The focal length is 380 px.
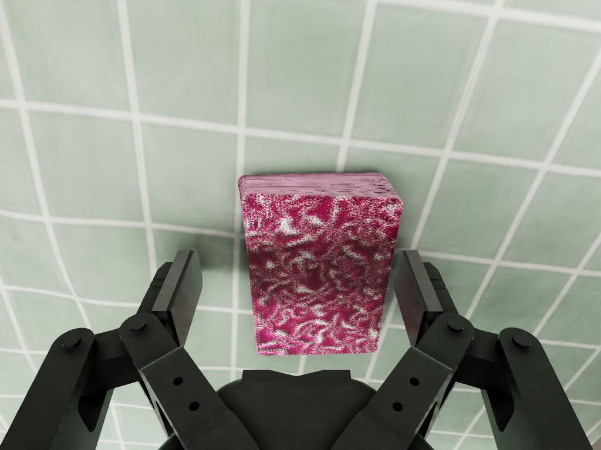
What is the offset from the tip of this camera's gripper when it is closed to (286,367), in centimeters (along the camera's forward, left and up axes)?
(4.7, 0.7, -6.7)

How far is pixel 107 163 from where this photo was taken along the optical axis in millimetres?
148

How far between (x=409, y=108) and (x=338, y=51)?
0.106ft

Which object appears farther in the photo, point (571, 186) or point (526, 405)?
point (571, 186)

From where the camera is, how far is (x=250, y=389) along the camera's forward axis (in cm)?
10.3

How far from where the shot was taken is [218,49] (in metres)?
0.125

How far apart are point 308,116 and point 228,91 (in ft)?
0.096

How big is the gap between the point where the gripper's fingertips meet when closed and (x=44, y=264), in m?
0.118

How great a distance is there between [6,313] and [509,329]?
232mm

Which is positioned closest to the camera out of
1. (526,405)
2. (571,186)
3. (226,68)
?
(526,405)

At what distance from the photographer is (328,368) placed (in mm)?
216

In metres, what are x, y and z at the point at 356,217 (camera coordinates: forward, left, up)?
(0.139, -0.021, 0.003)

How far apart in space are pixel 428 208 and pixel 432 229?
0.43 inches

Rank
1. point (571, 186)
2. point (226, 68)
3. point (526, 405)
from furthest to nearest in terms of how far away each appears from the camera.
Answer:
point (571, 186) → point (226, 68) → point (526, 405)

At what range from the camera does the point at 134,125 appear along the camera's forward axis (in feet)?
0.460

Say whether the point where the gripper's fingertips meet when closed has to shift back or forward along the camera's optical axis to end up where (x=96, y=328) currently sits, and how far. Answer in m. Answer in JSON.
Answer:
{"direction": "forward", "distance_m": 0.031}

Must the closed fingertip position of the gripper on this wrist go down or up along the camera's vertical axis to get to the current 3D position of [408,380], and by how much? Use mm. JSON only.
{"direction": "down", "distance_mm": 26}

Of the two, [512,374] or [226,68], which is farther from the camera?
[226,68]

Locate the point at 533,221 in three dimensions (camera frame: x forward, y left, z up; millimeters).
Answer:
(159, -98, 1)

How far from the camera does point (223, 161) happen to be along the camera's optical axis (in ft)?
0.484

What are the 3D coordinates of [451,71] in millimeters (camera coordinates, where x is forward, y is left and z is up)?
(128, -51, 52)

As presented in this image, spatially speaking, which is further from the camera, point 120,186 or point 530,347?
point 120,186

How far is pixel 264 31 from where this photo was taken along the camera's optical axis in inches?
4.78

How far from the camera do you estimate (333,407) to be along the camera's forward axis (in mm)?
99

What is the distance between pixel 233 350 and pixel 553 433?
0.507 feet

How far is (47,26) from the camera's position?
0.123 m

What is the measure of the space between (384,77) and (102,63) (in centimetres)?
9.6
